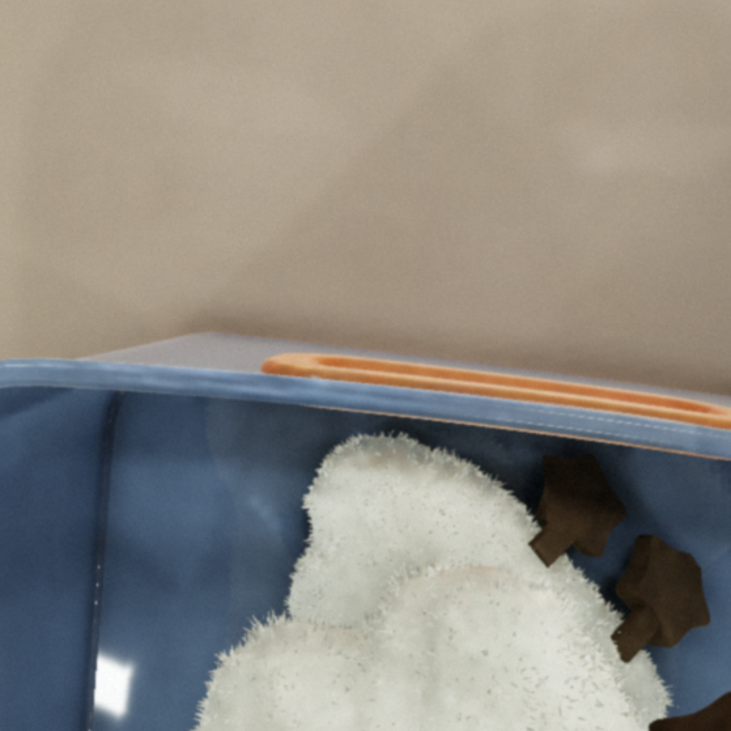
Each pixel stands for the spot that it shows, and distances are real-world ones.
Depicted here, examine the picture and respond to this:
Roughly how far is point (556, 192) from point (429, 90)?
38 millimetres

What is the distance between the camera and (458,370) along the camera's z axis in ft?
0.48

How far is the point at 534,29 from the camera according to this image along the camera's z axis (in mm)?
185

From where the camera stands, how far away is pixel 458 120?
0.625ft

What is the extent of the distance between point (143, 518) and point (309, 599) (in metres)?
0.06

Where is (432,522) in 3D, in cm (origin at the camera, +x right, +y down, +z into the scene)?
(1.4, 3.2, 16.8)

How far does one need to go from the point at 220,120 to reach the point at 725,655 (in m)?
0.17

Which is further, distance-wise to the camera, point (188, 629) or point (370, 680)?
point (188, 629)

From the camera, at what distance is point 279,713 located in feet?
0.38

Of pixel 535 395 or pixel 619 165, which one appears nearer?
pixel 535 395

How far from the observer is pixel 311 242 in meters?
0.20

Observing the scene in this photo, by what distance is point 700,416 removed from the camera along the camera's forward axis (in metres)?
0.12

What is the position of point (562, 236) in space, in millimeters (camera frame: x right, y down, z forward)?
(47, -31, 192)

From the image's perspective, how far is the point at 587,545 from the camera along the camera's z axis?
174mm

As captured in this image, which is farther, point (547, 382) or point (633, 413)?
point (547, 382)

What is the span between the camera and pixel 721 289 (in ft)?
0.62

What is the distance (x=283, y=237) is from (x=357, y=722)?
0.12m

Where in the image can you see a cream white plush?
(392,702)
